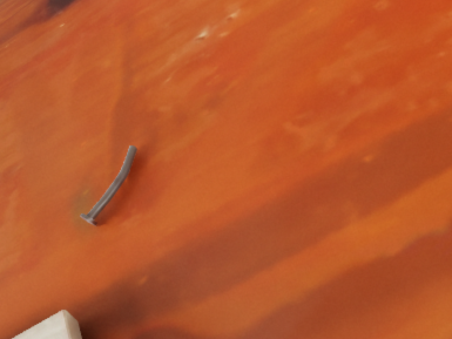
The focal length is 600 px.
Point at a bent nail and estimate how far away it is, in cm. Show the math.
Position in the image: (117, 181)
Opposite edges: (87, 221), (136, 148)
Span in the image = √((136 - 87)² + (221 - 148)²) = 88 px
Real span ≈ 2.2 cm
Depth = focal length · real span / span in the image = 600 · 2.2 / 88 = 15.0 cm
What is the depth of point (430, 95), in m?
0.119
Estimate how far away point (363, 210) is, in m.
0.110
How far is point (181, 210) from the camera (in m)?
0.130
